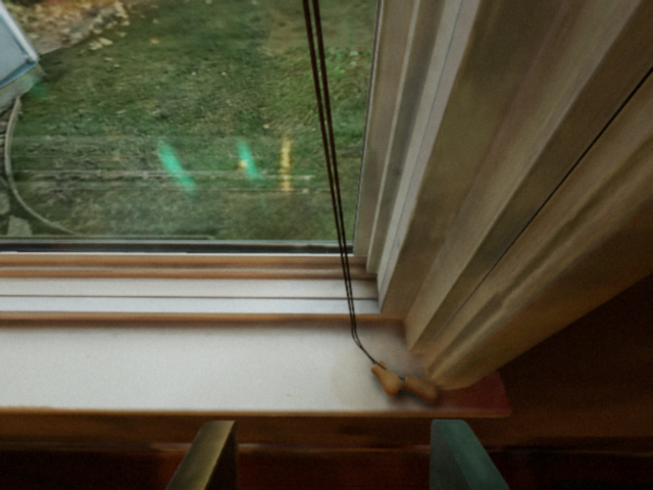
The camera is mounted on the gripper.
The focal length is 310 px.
Roughly how much farther back than the point at (610, 288) is the blind cord at (415, 387)? Answer in a sentence.
Taking the point at (610, 288) as the reference, the blind cord at (415, 387) is farther away by 5.8 inches.
Roughly how much farther back than the point at (564, 47) is the point at (596, 298)? Answer in a sentence.
Taking the point at (564, 47) as the reference, the point at (596, 298) is farther away by 1.5 inches.
Roughly how much farther back than the point at (481, 86) is the point at (381, 140)? Answer in a sentence.
Taking the point at (481, 86) as the reference, the point at (381, 140) is farther away by 3.5 inches.
Roughly how much farther back than the point at (555, 311) is the point at (560, 472)? Answer in a sentence.
Taking the point at (555, 311) as the reference, the point at (560, 472) is farther away by 35.3 inches.
